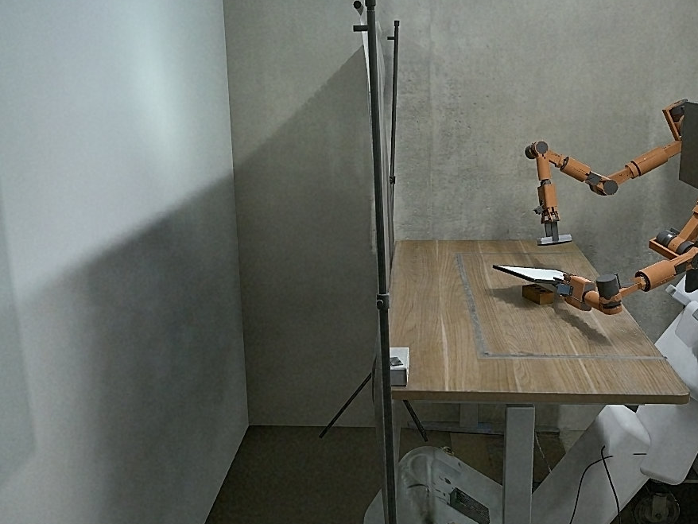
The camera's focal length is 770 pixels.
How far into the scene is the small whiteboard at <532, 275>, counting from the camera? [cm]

238 centimeters.

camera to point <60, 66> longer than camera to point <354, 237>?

No.

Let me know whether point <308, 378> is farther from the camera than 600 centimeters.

No.

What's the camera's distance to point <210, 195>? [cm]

289 centimeters.

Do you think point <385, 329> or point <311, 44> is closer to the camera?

Point <385, 329>.

